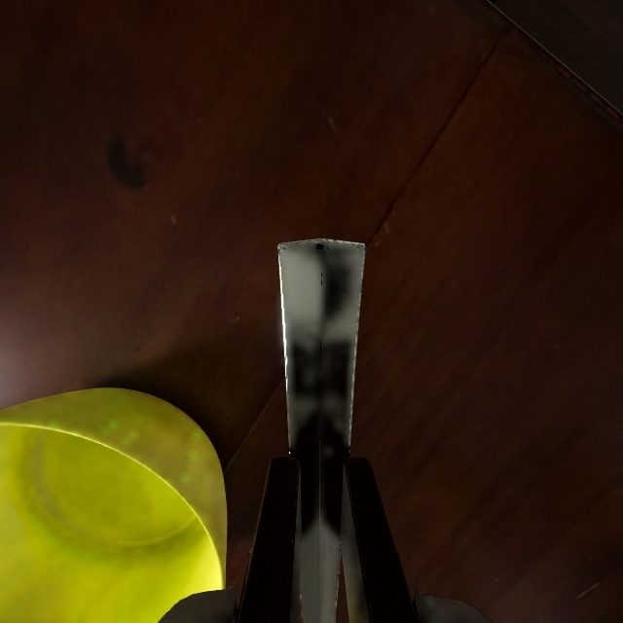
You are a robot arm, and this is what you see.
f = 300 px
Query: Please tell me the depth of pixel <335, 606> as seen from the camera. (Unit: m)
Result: 0.074 m or so.
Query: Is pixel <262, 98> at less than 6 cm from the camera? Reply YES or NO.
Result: NO.
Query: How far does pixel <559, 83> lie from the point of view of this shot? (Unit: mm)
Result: Depth: 114 mm.
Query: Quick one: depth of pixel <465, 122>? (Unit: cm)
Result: Close to 11.6 cm.
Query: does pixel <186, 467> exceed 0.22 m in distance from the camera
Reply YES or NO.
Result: NO.
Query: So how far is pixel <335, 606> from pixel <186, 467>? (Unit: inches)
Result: They're about 2.3 in apart.
